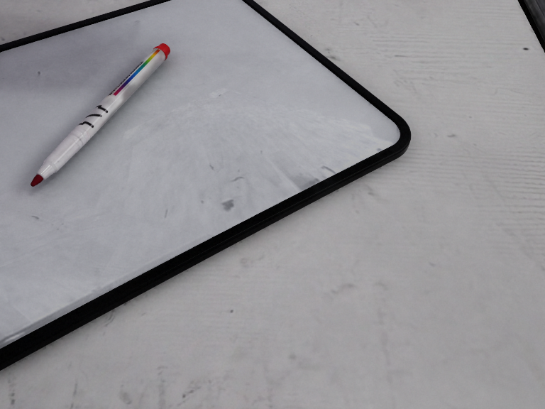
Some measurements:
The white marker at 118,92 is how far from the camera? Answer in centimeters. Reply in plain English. The estimated depth of the white marker at 118,92 from the camera is 30.4 cm.
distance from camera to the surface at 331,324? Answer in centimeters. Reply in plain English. Along the camera's viewing axis, the surface at 331,324 is 23.2 cm out.
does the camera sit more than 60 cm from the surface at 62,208 no
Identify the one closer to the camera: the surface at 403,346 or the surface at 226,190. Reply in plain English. Depth-wise, of the surface at 403,346 and the surface at 226,190, the nearer is the surface at 403,346.
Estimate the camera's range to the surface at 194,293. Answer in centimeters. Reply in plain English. The camera is separated from the surface at 194,293 by 24.0 cm.
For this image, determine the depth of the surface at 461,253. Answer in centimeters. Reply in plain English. The surface at 461,253 lies at roughly 26.0 cm from the camera.
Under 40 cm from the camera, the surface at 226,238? yes
